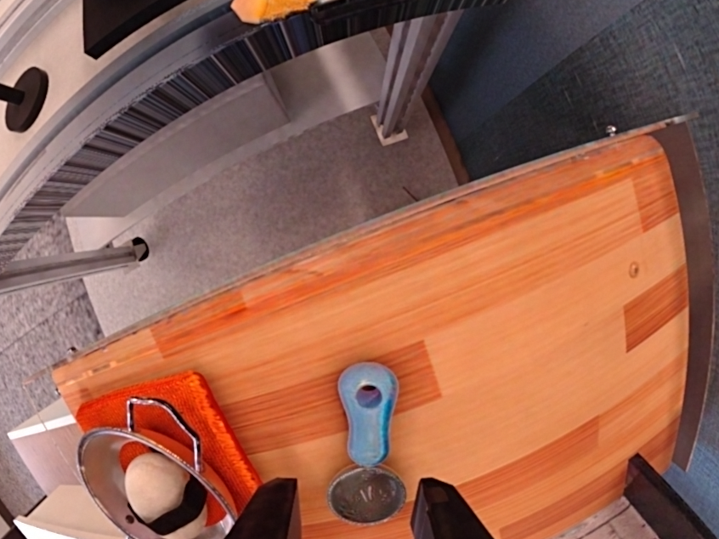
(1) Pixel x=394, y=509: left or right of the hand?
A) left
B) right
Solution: B
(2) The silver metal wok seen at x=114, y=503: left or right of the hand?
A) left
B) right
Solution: A
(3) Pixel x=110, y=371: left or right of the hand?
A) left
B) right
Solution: A
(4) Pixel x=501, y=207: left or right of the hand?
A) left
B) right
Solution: B
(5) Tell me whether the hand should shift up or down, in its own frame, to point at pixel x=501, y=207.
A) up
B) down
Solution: A
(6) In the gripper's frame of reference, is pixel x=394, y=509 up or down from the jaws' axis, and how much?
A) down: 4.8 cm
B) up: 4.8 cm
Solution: A
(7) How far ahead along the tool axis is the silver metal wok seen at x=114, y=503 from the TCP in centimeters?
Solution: 3.2 cm.
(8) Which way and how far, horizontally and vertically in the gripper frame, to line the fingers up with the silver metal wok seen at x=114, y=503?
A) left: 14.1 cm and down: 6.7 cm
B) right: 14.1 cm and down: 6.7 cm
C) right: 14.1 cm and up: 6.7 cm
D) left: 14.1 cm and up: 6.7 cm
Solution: A
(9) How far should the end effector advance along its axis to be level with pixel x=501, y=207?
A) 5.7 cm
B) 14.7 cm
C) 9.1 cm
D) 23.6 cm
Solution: A
